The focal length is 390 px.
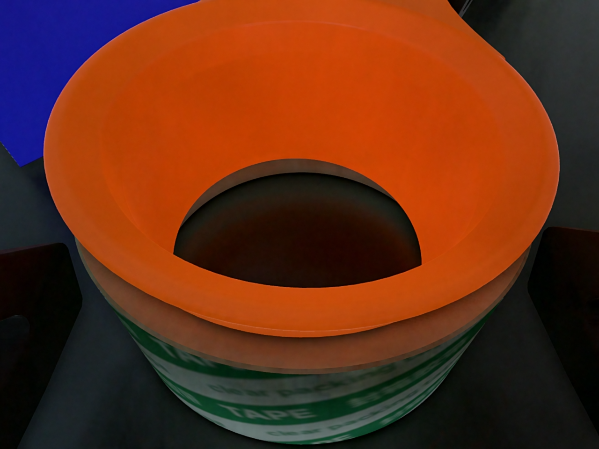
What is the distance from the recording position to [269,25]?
90mm

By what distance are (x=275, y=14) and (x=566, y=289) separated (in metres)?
0.081

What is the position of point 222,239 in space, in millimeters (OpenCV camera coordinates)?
(-22, 4, 113)

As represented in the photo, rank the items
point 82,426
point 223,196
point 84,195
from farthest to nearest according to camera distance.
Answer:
1. point 223,196
2. point 82,426
3. point 84,195

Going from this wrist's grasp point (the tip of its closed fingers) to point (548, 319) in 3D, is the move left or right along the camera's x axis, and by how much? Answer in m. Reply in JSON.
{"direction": "right", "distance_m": 0.044}

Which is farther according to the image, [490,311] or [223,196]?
[223,196]

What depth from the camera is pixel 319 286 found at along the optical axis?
10.3 centimetres

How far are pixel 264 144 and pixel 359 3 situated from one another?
0.146 feet

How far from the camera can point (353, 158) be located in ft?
0.380

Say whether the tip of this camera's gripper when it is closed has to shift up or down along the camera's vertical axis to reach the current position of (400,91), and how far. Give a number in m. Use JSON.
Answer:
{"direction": "up", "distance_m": 0.039}

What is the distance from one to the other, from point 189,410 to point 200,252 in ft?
0.139

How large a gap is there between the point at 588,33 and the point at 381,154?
18.6cm

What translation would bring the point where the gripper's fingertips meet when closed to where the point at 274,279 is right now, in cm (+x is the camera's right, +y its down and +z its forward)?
(-0.7, 0.7, 2.8)

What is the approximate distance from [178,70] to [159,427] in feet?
0.246

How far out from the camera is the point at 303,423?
0.067 meters

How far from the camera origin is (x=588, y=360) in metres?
0.061

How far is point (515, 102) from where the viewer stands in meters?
0.069

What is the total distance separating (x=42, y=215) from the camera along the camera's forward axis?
120 millimetres

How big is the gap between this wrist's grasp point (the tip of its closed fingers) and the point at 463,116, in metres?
0.044

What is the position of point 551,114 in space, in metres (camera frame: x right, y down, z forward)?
(0.102, -0.044, 0.157)

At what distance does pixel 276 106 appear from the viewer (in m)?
0.106

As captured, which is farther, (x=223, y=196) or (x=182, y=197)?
(x=223, y=196)

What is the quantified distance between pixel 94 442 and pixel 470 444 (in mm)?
75

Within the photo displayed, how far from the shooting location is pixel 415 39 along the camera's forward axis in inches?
3.32

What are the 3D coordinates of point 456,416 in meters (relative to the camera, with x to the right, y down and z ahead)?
(0.033, 0.040, 0.081)

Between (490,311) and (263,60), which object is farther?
(263,60)

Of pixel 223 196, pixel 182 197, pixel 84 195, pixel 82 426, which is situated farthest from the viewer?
pixel 223 196
